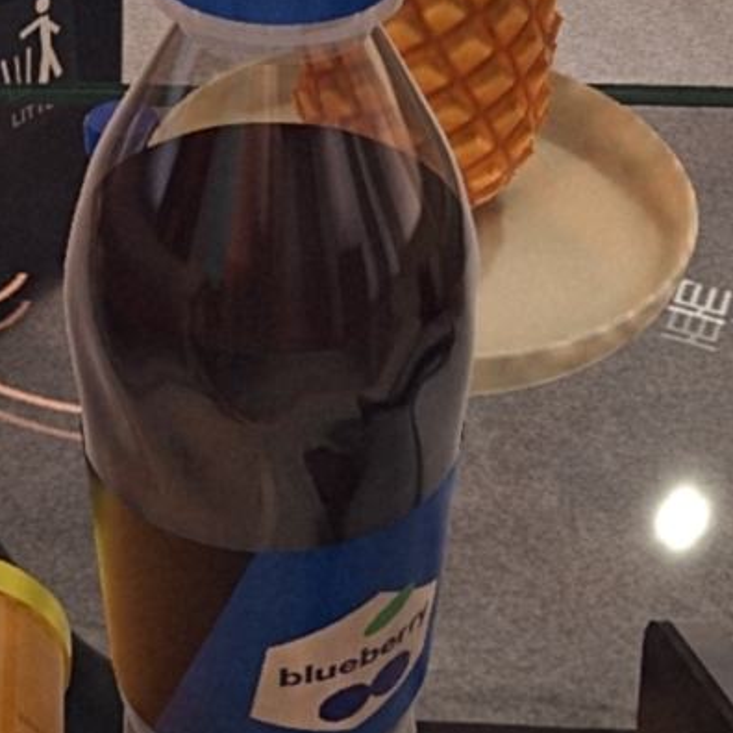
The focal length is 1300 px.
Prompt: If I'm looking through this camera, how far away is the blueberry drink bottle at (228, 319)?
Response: Maybe 17.0 centimetres.

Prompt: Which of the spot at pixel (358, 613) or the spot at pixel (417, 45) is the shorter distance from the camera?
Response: Closer: the spot at pixel (358, 613)

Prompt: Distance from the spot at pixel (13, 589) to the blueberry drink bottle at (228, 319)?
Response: They're about 12.9 centimetres apart.

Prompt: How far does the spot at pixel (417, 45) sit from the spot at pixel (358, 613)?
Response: Close to 24.9 centimetres.

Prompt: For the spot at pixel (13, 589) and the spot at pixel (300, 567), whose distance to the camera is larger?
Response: My answer is the spot at pixel (13, 589).

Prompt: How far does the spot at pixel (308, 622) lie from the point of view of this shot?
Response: Close to 20.7 centimetres.

